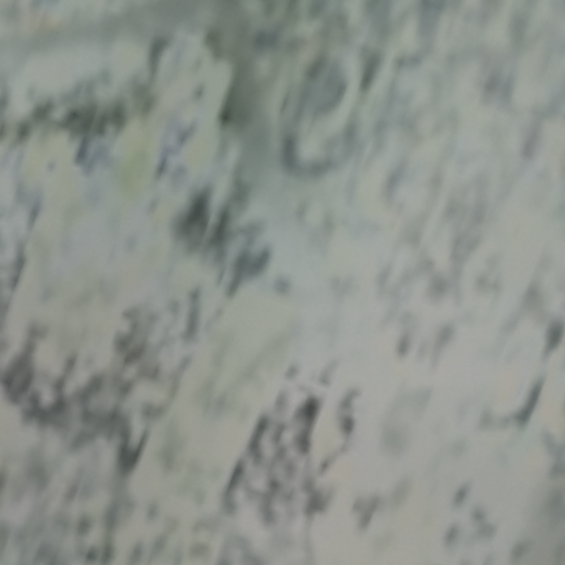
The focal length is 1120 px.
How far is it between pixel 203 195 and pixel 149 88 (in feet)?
0.046

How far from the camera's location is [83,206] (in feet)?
0.439

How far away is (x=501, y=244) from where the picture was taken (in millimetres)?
130

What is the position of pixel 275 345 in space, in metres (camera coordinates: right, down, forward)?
(-0.001, 0.007, 0.134)

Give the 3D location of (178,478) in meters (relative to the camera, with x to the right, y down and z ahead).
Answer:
(-0.012, 0.024, 0.136)

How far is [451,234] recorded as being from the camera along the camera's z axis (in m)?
0.131

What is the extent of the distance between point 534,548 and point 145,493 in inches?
1.85

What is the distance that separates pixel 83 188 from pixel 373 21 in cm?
3.9

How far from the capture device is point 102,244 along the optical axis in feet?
0.440

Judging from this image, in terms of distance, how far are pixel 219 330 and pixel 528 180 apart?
1.58 inches

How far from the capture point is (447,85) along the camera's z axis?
129 mm

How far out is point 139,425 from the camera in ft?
0.445

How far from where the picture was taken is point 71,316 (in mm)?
135

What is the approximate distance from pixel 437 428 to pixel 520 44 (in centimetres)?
4.6

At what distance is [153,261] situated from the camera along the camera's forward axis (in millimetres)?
134

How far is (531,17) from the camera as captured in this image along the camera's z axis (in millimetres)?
128

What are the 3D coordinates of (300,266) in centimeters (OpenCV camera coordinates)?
(0.2, -0.2, 13.2)

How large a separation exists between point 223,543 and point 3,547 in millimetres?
27
